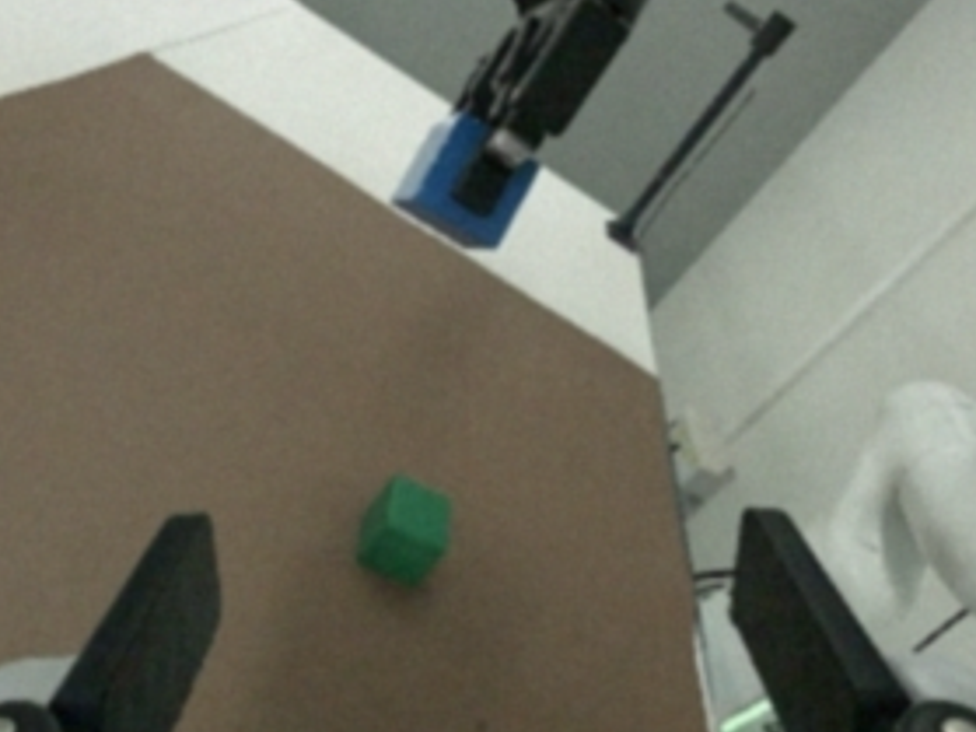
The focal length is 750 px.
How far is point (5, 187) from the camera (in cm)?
62.2
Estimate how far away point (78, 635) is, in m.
0.397
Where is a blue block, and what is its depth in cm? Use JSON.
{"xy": [449, 134], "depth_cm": 35.3}
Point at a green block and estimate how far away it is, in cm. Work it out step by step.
Location: (407, 537)
Opposite edges: (385, 577), (426, 487)
Apparent size = √((426 - 385)² + (577 - 487)²) = 99 px
Physical size ≈ 6.8 cm
Depth = focal length × physical size / apparent size = 750 × 6.8 / 99 = 51.5 cm
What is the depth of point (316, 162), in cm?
97.1
